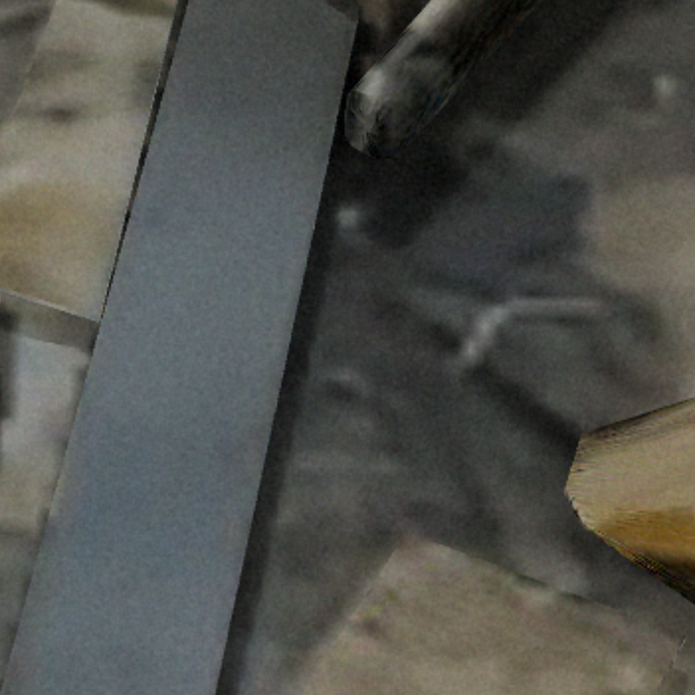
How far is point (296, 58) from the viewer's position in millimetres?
721

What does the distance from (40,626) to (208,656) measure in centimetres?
1.9

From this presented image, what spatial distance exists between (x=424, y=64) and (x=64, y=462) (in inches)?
3.00

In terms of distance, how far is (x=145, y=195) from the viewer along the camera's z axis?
2.307 ft

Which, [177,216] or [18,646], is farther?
[177,216]

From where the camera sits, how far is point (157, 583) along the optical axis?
66.0cm

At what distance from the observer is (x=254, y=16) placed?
0.726 meters

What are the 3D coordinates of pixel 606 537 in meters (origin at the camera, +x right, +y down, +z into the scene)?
(0.028, 0.020, 0.641)

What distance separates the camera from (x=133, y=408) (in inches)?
26.72

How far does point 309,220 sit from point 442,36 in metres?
0.033

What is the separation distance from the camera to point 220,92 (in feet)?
2.350

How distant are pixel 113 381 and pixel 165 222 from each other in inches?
1.05

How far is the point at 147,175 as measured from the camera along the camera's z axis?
0.706 metres

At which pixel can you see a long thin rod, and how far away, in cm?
(381, 121), 71.1 cm

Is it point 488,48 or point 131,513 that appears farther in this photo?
point 488,48

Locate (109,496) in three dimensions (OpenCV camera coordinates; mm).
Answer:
(-27, 17, 669)

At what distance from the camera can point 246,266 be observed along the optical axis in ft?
2.282
